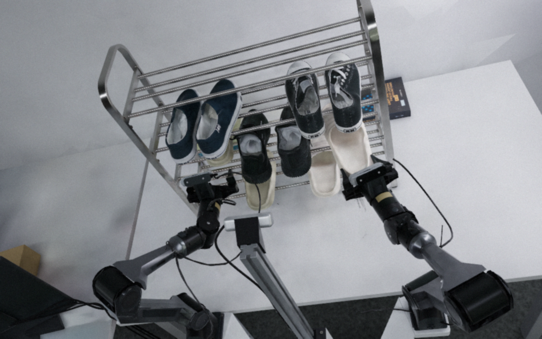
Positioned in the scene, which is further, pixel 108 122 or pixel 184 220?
pixel 108 122

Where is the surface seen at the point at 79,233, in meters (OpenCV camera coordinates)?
(-0.723, 0.242, 1.614)

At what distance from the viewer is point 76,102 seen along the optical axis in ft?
5.524

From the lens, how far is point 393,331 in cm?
112.4

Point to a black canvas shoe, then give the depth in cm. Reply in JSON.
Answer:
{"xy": [314, 126], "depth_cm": 104.5}

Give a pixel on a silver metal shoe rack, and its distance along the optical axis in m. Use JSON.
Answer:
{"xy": [372, 58], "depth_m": 0.963}

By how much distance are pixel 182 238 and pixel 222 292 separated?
0.365m

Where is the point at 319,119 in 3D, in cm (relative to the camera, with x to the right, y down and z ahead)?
(11.9, -12.2, 104.1)

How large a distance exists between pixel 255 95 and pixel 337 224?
0.624 meters

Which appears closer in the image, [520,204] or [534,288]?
[520,204]

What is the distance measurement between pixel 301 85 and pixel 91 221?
1022mm

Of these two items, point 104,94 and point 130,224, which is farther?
point 130,224

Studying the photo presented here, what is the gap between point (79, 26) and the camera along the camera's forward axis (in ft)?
4.658

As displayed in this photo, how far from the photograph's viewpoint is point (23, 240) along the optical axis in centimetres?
167.7

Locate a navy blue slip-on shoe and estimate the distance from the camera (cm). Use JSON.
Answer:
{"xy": [210, 131], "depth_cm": 117.1}

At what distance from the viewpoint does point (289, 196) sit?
144.2 cm

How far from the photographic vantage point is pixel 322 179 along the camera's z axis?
133.6 centimetres

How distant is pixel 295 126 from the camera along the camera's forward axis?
1218 millimetres

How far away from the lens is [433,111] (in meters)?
1.489

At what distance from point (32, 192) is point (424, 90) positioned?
1.650 meters
